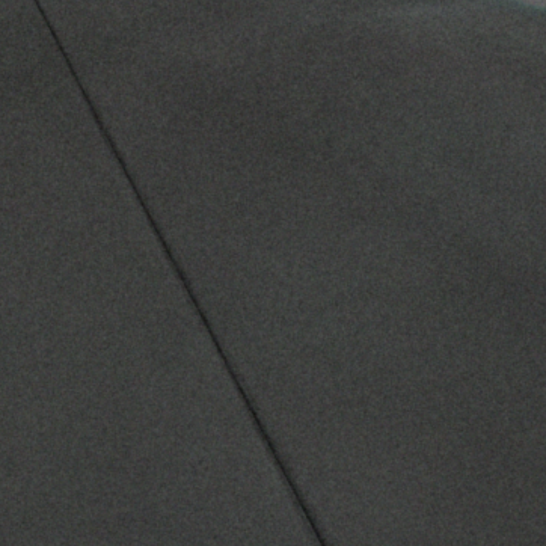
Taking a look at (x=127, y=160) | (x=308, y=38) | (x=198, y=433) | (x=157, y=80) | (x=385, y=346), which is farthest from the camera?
(x=308, y=38)

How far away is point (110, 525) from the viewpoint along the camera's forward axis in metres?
0.23

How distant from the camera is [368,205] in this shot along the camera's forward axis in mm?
336

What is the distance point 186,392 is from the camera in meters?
0.27

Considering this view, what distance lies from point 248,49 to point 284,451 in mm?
208

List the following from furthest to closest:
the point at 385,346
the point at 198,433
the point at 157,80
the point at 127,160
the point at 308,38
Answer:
the point at 308,38 > the point at 157,80 > the point at 127,160 > the point at 385,346 > the point at 198,433

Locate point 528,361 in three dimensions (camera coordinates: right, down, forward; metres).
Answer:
(0.062, 0.021, 0.282)

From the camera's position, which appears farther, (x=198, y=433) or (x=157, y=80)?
(x=157, y=80)

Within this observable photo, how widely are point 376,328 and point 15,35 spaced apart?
201mm

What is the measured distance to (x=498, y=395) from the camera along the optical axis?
271mm

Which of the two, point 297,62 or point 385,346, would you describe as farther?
point 297,62

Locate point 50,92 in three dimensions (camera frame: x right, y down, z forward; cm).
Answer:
(-7.3, -5.9, 38.2)

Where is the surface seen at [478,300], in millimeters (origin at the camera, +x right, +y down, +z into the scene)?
(53, 7, 301)

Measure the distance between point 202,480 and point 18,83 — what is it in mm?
192

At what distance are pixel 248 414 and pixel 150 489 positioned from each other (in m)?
0.03

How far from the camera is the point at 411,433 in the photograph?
0.847ft

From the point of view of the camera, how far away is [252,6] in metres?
0.45

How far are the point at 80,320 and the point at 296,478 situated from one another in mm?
72

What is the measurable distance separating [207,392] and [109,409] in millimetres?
23

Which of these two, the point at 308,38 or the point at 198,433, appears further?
the point at 308,38

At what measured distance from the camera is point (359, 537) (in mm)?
233

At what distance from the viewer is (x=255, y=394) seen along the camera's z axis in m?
0.27

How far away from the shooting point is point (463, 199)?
13.48 inches
